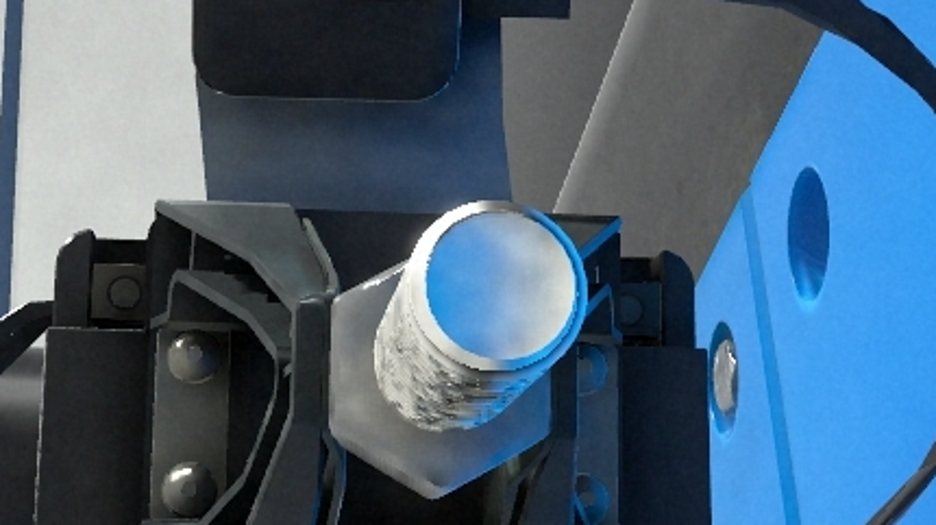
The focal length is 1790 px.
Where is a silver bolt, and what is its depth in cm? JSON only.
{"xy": [469, 312], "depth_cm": 15.1}
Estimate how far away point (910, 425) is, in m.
0.448
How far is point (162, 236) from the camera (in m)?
0.266
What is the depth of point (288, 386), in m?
0.201
